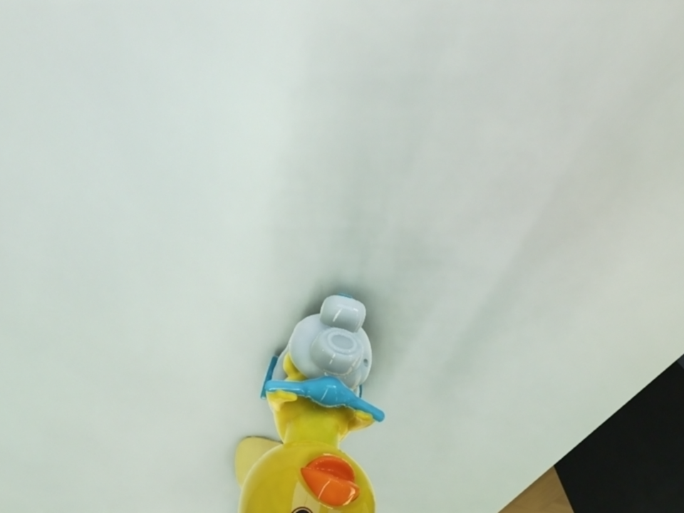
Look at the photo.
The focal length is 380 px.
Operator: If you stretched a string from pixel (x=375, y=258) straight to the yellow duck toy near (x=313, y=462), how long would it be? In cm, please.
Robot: About 9.4cm.
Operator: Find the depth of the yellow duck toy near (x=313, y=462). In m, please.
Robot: About 0.136m.
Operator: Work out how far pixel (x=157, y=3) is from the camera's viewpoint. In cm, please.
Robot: That's 13.5cm.
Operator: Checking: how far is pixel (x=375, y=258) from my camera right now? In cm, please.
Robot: Roughly 18.8cm.
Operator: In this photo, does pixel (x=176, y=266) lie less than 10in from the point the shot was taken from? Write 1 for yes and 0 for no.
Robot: 1
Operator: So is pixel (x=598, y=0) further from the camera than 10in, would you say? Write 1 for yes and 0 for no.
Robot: 0
